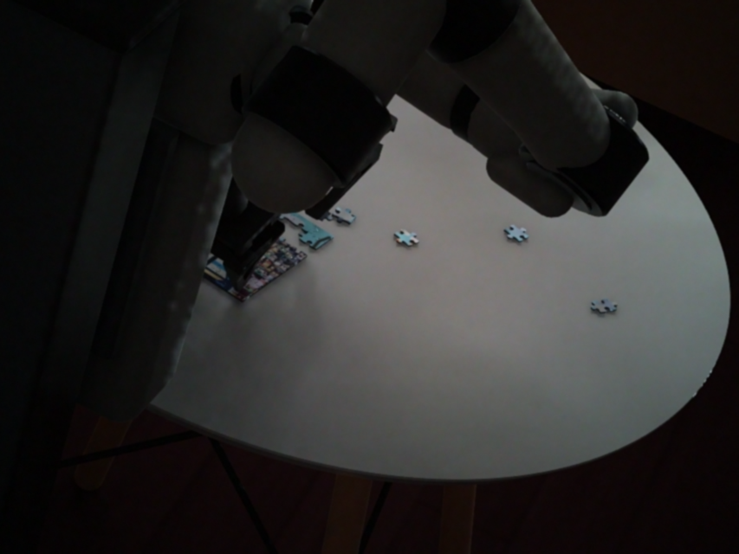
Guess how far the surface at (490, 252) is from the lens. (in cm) Approximately 289 centimetres.
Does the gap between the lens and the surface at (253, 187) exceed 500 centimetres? No.
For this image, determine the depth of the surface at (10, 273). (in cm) Approximately 223 centimetres.
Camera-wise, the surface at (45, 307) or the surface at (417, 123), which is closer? The surface at (45, 307).
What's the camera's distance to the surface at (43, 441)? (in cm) Approximately 236 centimetres.
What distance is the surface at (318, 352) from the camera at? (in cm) Approximately 270 centimetres.
